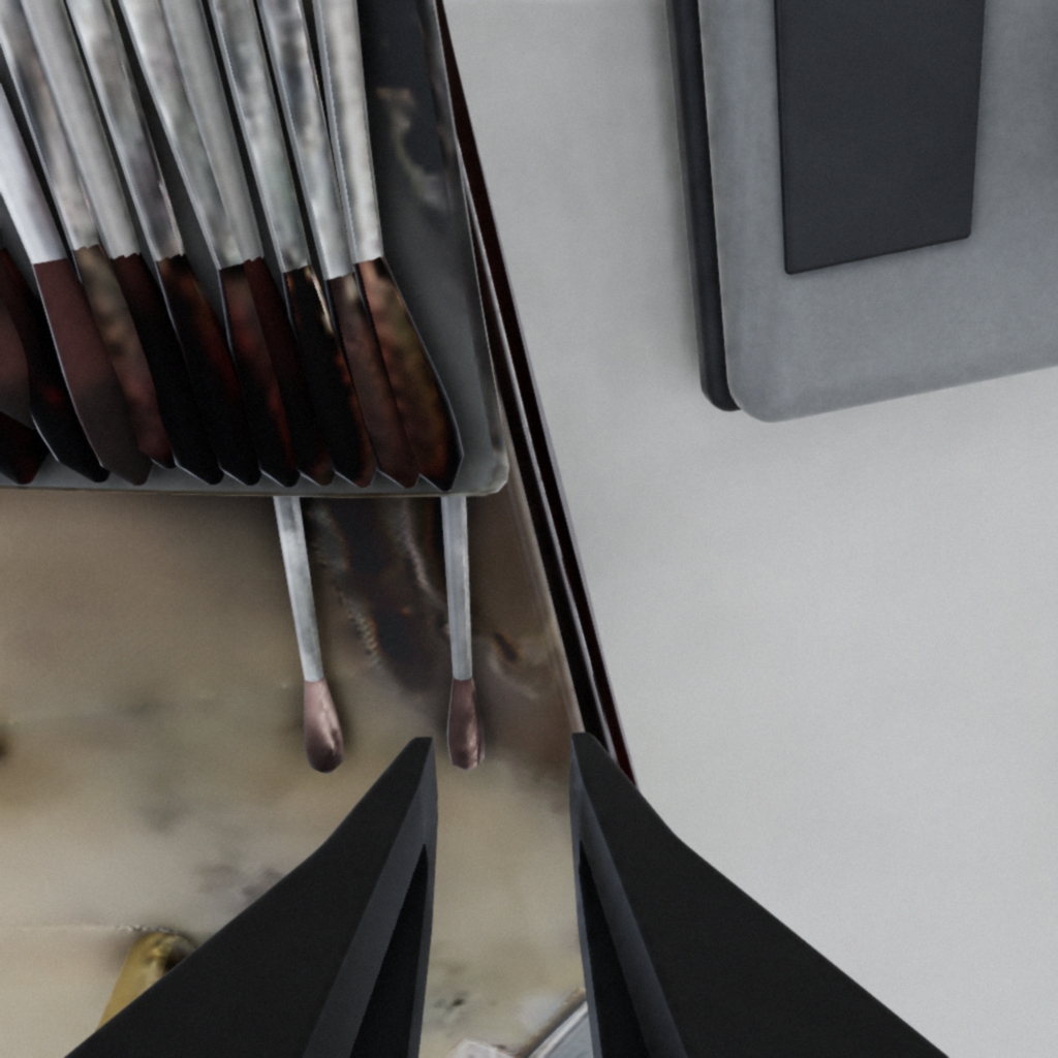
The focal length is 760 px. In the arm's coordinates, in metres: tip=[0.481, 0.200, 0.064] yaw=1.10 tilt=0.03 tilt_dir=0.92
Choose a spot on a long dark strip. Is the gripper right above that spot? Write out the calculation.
Long dark strip: pixel (507, 314)
Where the gripper would land: (499, 690)
Gap right in the image ≈ 0.004 m
Gap up in the image ≈ 0.058 m
Image right, in the arm's axes = (cos(yaw), sin(yaw)) = (cos(1.10), sin(1.10)) = (0.454, 0.891)
Image up, in the arm's axes = (-sin(yaw), cos(yaw)) = (-0.891, 0.454)
Move = gap right × image right + gap up × image up = 0.004 × (0.454, 0.891) + 0.058 × (-0.891, 0.454) = (-0.050, 0.030) m
Goal = tip + move = (0.481, 0.200) + (-0.050, 0.030) = (0.431, 0.230) m
Length of the move = √((-0.050)² + 0.030²) = 0.058 m
Lined up (within 0.02 m)? 0.058 ≥ 0.02, so no
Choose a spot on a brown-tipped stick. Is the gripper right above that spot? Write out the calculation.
Brown-tipped stick: pixel (471, 743)
Where the gripper would land: (499, 690)
Gap right in the image ≈ -0.005 m
Gap up in the image ≈ -0.006 m
Image right, in the arm's axes = (cos(yaw), sin(yaw)) = (cos(1.10), sin(1.10)) = (0.454, 0.891)
Image up, in the arm's axes = (-sin(yaw), cos(yaw)) = (-0.891, 0.454)
Move = gap right × image right + gap up × image up = -0.005 × (0.454, 0.891) + (-0.006) × (-0.891, 0.454) = (0.003, -0.007) m
Goal = tip + move = (0.481, 0.200) + (0.003, -0.007) = (0.484, 0.193) m
Length of the move = √(0.003² + (-0.007)²) = 0.008 m
Lined up (within 0.02 m)? 0.008 < 0.02, so yes
